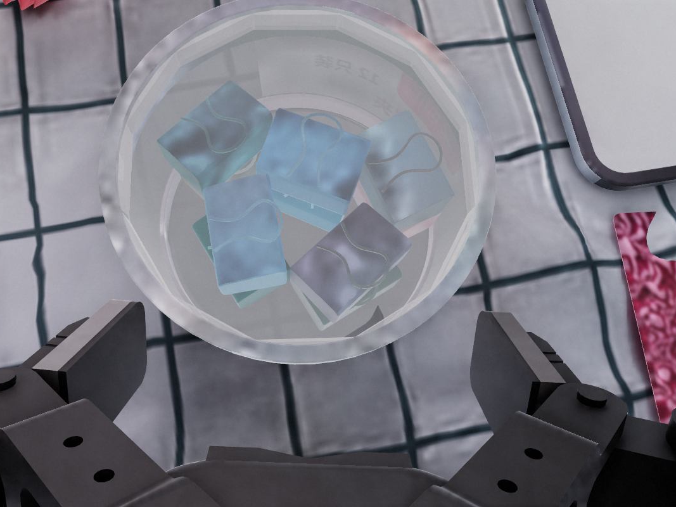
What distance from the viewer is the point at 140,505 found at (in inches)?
2.53

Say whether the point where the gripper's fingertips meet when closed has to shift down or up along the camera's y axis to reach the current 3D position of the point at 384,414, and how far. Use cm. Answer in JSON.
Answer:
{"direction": "down", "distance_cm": 3.4}

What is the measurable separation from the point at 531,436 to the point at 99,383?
8.4 cm

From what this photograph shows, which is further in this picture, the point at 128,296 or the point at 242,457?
the point at 128,296

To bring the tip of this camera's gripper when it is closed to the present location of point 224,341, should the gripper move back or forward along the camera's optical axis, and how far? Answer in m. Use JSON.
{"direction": "back", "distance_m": 0.018}

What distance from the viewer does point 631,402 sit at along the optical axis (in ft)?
0.669

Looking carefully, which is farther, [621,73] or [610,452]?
[621,73]

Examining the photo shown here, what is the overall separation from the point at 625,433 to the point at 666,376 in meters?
0.116

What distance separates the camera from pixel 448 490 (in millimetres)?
74

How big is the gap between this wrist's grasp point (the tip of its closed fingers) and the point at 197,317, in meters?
0.031

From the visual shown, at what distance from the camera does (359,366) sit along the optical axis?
198 millimetres

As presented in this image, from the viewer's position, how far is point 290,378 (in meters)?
0.194

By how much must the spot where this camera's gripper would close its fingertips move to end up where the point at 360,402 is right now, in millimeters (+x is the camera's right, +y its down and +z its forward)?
(15, 30, 40)

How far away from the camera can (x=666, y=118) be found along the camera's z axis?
0.226m

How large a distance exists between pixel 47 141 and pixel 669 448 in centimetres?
20.9

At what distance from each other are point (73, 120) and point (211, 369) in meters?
0.106

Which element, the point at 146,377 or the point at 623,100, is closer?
the point at 146,377

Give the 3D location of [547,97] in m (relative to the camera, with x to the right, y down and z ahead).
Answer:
(0.081, -0.060, 0.231)

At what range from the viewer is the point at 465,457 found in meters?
0.193

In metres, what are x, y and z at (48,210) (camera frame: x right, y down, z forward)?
(-0.102, -0.015, 0.203)

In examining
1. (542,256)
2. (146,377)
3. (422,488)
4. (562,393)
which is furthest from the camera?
(542,256)

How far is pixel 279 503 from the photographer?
3.07 inches

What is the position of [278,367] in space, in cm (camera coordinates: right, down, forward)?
(-2.0, 3.8, 19.5)

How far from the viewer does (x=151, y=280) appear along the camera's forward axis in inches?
5.49

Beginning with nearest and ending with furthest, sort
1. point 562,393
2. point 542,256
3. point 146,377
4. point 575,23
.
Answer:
1. point 562,393
2. point 146,377
3. point 542,256
4. point 575,23

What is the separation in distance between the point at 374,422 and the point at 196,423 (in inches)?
2.28

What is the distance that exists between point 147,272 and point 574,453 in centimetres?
10.0
